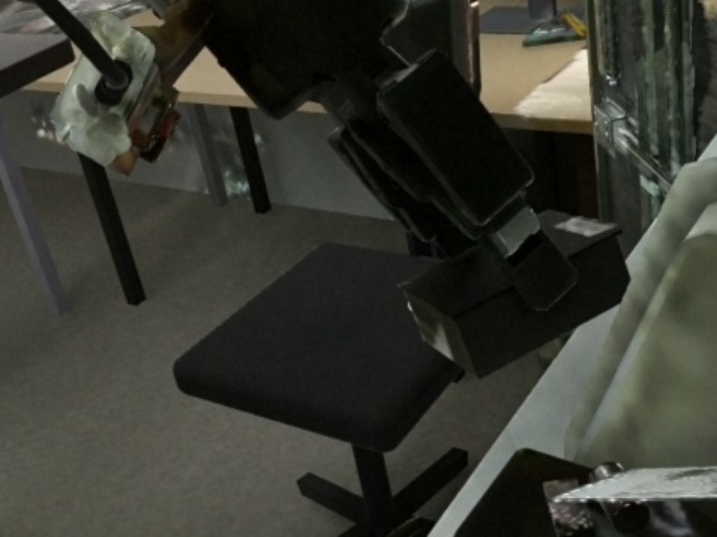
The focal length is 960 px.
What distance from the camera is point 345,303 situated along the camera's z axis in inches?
62.51

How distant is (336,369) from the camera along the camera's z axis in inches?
56.28

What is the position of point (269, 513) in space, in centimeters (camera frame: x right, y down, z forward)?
(-17.4, 48.3, 194.3)

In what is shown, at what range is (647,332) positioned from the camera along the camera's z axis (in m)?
0.217

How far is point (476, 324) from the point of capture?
0.362 m

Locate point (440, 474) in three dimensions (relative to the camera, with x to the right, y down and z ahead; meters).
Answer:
(0.158, 0.392, 1.852)

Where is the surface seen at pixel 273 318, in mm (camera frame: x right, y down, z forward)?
(-137, 81, 1588)

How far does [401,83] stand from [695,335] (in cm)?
14.5

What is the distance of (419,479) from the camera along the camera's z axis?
1.838 metres

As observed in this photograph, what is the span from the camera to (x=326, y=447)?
208.5cm

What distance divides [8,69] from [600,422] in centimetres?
71.0

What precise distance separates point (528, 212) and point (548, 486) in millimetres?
142

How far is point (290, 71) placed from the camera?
1.157ft

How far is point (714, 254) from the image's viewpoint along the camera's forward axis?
19.8cm

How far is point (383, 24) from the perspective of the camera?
35.3 centimetres

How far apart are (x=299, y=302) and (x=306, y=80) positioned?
1.275 meters

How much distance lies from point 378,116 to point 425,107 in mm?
35
